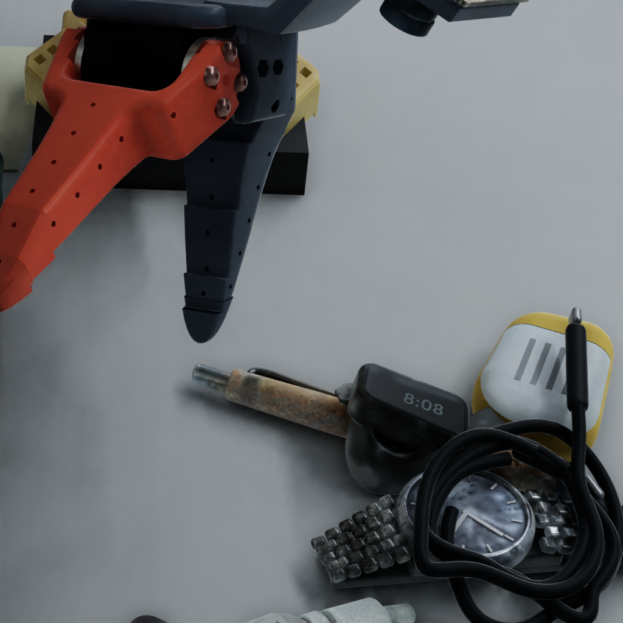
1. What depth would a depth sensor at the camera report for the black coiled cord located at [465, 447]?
Roughly 18.6 inches.
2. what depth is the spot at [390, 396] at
Roughly 19.2 inches.
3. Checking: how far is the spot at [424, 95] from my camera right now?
Roughly 26.9 inches.
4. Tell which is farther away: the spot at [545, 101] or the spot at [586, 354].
The spot at [545, 101].
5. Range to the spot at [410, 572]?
Roughly 18.4 inches.
